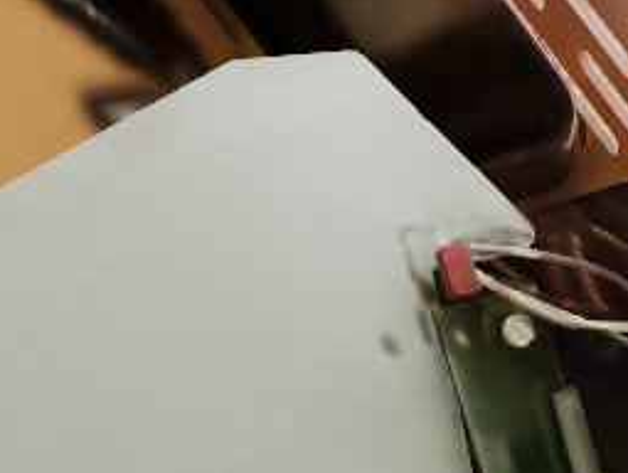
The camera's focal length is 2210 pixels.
- the spot at pixel (x=52, y=8) depth (from camera): 504 mm
- measured depth of the white cover at pixel (x=254, y=417): 393 mm
- depth reading for the spot at pixel (x=129, y=185): 397 mm
- the spot at pixel (x=619, y=222) z-depth: 429 mm
